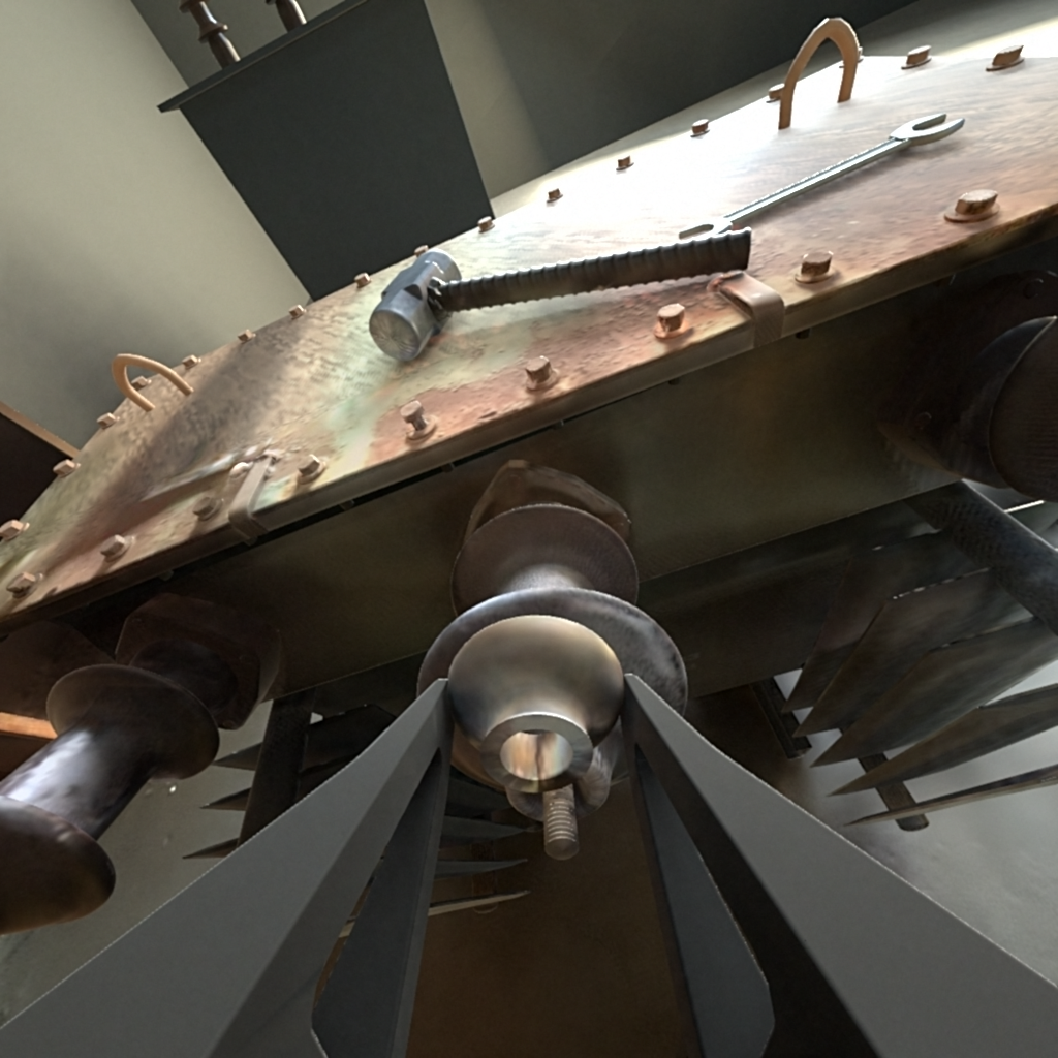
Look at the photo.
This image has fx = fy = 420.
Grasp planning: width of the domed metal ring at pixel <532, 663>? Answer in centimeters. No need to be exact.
~4 centimeters

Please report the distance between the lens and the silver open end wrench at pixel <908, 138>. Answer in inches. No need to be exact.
~12 inches

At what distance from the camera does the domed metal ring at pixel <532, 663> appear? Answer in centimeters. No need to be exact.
~9 centimeters

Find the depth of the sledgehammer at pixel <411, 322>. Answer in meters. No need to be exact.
~0.35 meters

